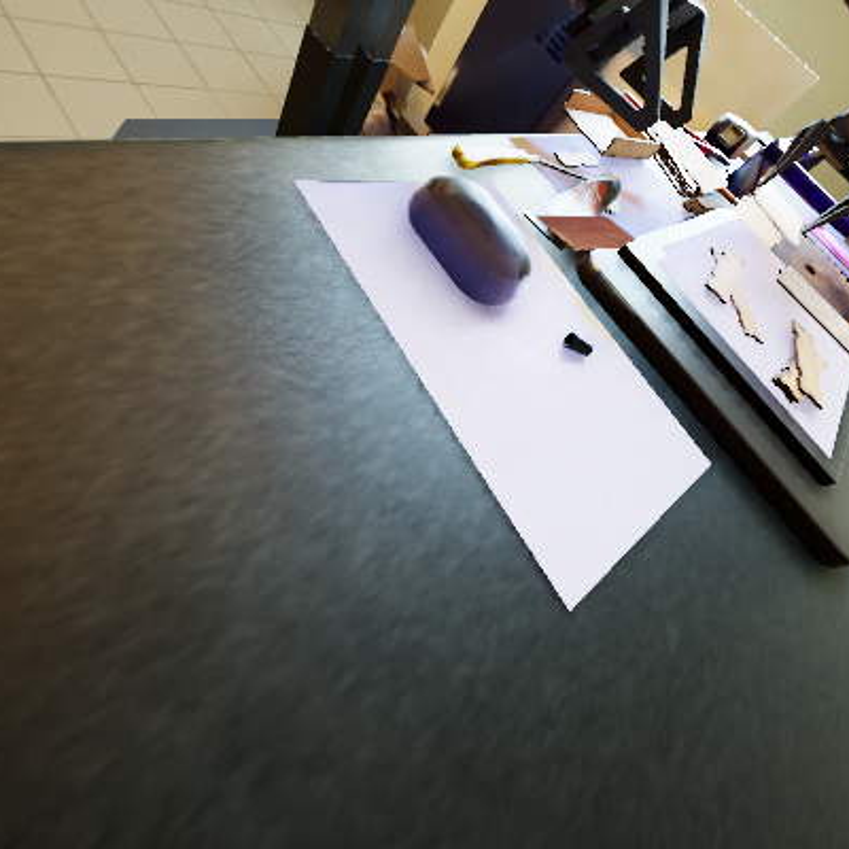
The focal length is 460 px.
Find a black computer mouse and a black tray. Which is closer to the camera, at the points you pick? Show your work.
Black computer mouse: pixel (487, 266), depth ~ 29.7 cm
Black tray: pixel (841, 525), depth ~ 35.2 cm
Compare the depths: 29.7 < 35.2
Answer: black computer mouse
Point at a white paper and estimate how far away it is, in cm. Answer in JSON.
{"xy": [580, 451], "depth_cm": 29.0}
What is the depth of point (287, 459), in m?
0.20
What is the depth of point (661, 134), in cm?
70.2
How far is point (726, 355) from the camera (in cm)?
38.4
